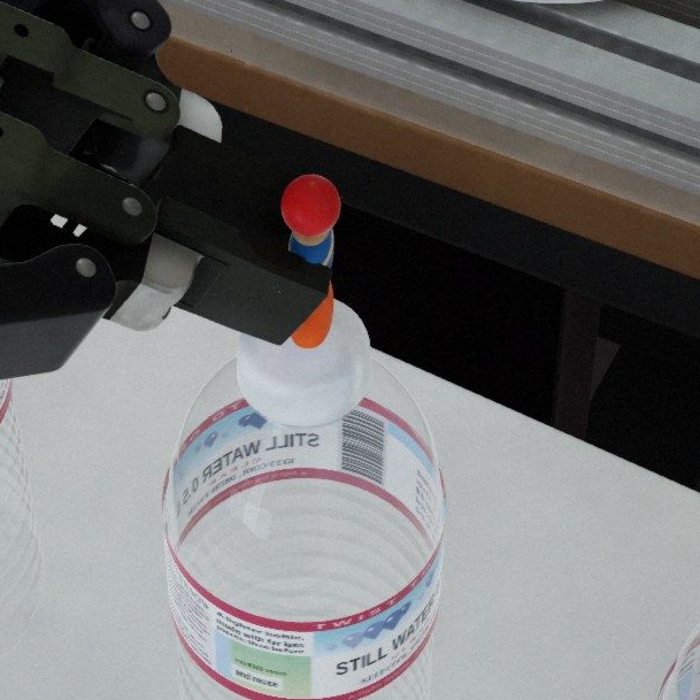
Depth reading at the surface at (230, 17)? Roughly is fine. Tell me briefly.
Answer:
The depth of the surface at (230, 17) is 94 centimeters.
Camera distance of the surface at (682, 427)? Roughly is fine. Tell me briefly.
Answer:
Measured from the camera, the surface at (682, 427) is 159 centimeters away.
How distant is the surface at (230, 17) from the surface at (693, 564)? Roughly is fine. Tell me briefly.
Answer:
The surface at (230, 17) lies at a distance from the surface at (693, 564) of about 28 centimeters.
